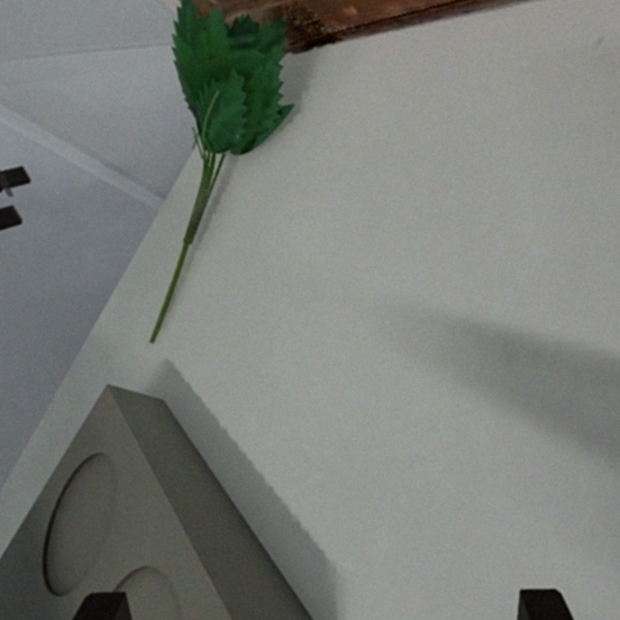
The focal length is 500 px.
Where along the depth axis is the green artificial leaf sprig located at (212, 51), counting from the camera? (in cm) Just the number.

41.4

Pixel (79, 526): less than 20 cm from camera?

no

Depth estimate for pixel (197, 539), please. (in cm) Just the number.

26.2

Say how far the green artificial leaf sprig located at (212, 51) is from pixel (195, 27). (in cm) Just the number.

2.3

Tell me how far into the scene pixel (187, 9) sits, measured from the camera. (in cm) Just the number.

41.2

